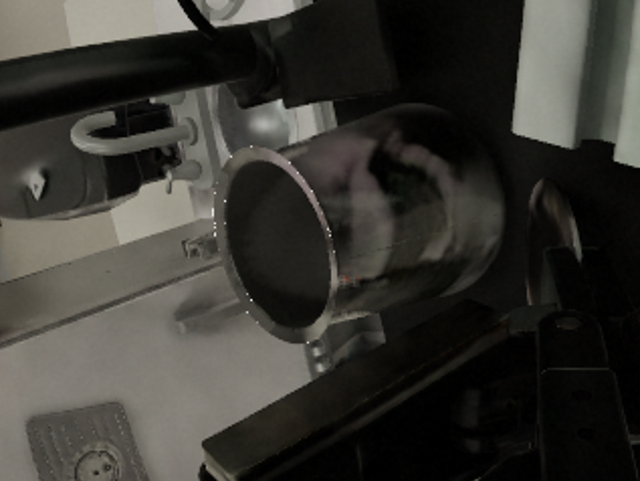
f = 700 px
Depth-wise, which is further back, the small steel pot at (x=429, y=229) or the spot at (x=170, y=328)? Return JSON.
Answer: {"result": "spot at (x=170, y=328)"}
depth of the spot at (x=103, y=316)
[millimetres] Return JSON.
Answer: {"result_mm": 584}
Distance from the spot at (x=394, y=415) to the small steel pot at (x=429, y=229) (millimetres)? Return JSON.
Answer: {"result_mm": 88}
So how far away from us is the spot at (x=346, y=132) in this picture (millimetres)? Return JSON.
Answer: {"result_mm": 191}
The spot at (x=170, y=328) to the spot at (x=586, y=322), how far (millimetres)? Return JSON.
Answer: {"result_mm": 542}
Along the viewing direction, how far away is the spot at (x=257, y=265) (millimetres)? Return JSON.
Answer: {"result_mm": 209}
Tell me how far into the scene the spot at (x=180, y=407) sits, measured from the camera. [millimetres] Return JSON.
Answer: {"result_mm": 632}
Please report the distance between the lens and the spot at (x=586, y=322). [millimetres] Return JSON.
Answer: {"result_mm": 121}
